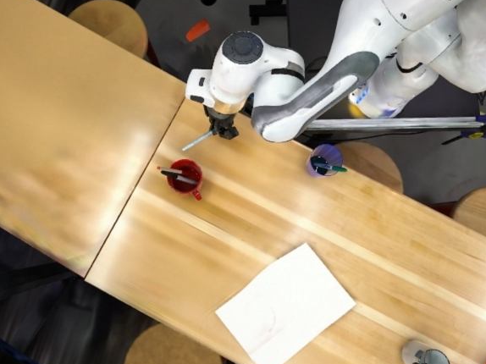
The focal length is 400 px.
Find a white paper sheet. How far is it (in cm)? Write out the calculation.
Position in the image: (265, 318)
Opposite edges: (240, 344), (329, 271)
Size in the image = √((329 − 240)² + (344 − 271)²) = 115 px
Real size ≈ 29.5 cm
Distance from the camera = focal length × real size ÷ size in the image = 400 × 29.5 ÷ 115 = 102.6 cm
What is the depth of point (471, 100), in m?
1.147
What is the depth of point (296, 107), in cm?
66.2
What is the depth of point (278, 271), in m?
1.034
